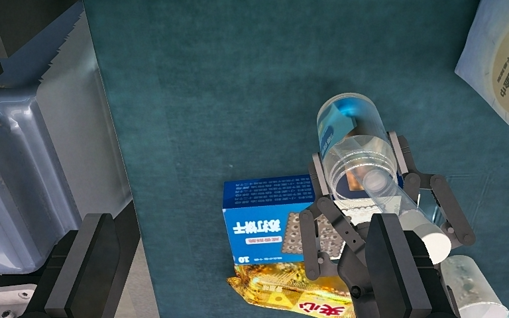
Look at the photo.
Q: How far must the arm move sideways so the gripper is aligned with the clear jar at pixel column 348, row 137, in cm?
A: 8.0 centimetres right
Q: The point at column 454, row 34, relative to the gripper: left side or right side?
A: right
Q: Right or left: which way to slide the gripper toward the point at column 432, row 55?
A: right
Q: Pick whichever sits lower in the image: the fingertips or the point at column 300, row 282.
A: the point at column 300, row 282
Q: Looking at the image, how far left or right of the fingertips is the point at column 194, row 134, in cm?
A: 6.3 centimetres left
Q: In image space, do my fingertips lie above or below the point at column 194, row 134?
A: below
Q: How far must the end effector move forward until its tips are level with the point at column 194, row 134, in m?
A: about 0.294 metres
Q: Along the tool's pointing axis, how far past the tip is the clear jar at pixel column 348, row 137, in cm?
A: about 18.0 centimetres
